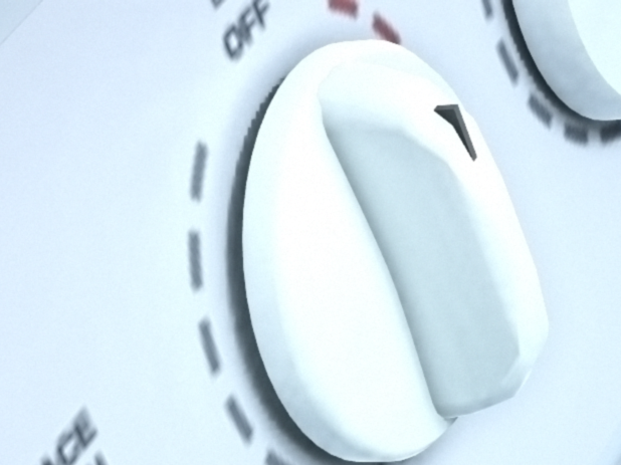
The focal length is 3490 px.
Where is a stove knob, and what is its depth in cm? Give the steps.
Pixel: (383, 303)
Opposite edges: (305, 58), (443, 433)
Apparent size = √((443 - 305)² + (433 - 58)²) = 400 px
Actual size ≈ 4.7 cm
Distance = focal length · actual size / apparent size = 3490 · 4.7 / 400 = 41.0 cm
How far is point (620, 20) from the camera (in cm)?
43.9
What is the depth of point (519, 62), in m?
0.436
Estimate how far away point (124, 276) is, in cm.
36.5
